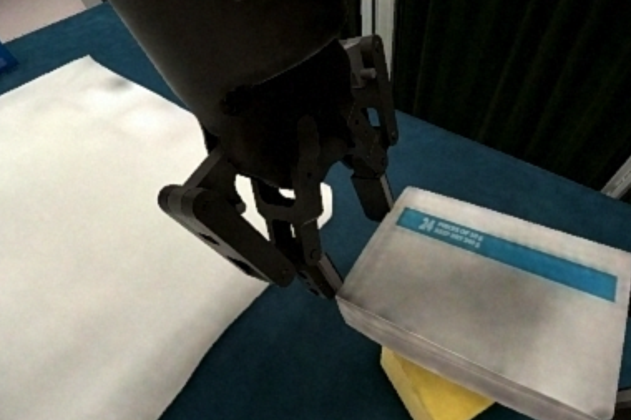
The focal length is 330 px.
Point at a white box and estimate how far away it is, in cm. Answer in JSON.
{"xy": [545, 301], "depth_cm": 16.9}
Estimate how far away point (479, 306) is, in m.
0.172
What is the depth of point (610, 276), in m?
0.173
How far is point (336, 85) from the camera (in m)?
0.142
